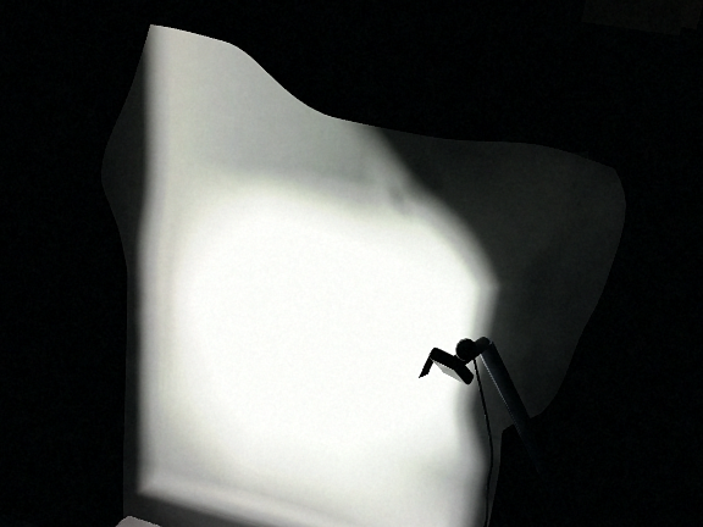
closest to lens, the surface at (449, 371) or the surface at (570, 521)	The surface at (449, 371).
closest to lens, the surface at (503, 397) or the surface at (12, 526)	The surface at (503, 397).
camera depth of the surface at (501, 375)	83.8 cm.
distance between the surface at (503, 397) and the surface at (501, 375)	3.4 cm.
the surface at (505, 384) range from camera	84.4 cm.
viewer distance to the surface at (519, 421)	86.6 cm.
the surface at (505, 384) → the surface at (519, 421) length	5.8 cm.
